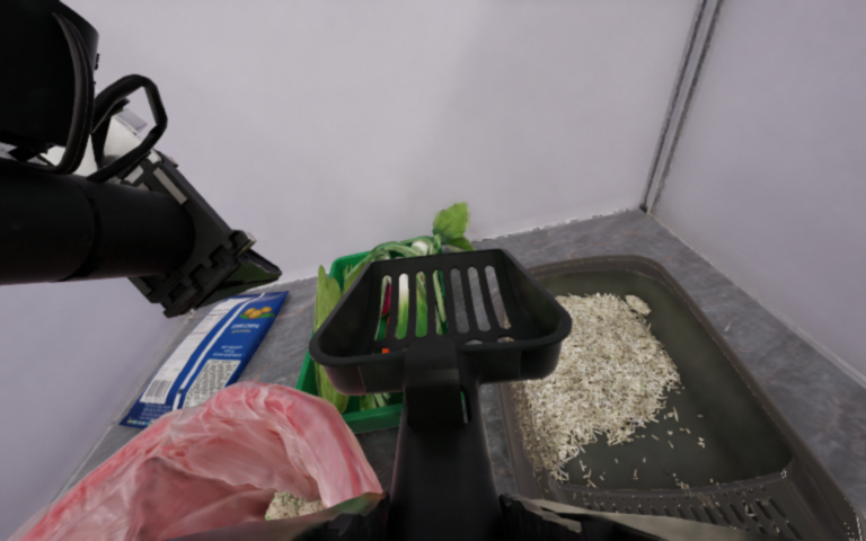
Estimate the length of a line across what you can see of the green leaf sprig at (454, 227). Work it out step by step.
Actual size ≈ 7.5 cm
Edge pixels: (433, 229), (469, 226)
Size in the image = sqrt((469 - 433)^2 + (229 - 226)^2) = 36 px
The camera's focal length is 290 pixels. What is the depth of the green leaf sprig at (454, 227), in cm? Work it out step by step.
Distance = focal length * actual size / size in the image = 290 * 7.5 / 36 = 60.4 cm
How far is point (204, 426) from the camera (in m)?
0.247
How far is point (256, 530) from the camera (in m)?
0.026
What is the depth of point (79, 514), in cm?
20.6
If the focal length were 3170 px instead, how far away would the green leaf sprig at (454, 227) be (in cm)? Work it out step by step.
Distance = focal length * actual size / size in the image = 3170 * 7.5 / 36 = 660.4 cm
